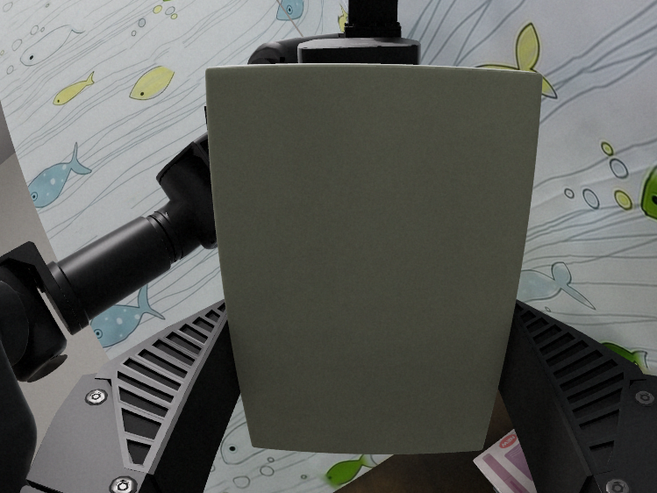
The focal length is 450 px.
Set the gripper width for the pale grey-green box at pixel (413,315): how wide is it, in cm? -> Approximately 7.5 centimeters.
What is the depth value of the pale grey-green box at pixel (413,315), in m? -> Around 0.110 meters.
